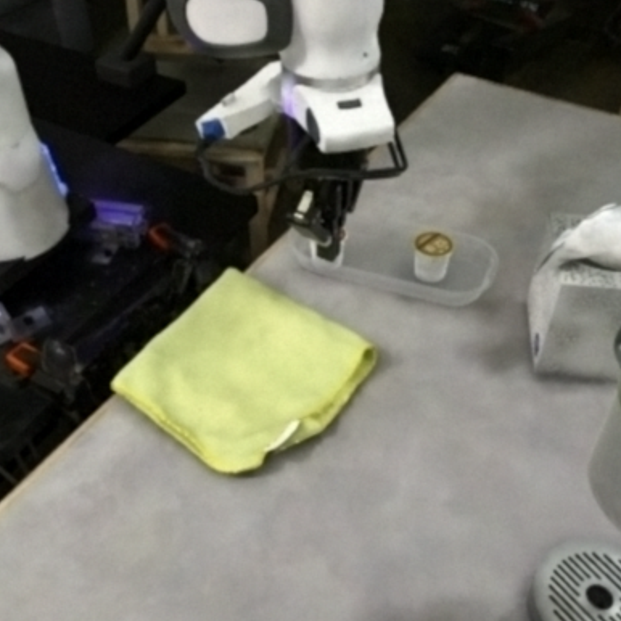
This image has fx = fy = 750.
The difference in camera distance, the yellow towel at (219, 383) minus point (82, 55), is -24.2 inches.
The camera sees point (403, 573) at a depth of 25.8 inches.
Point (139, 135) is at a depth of 67.0 inches.
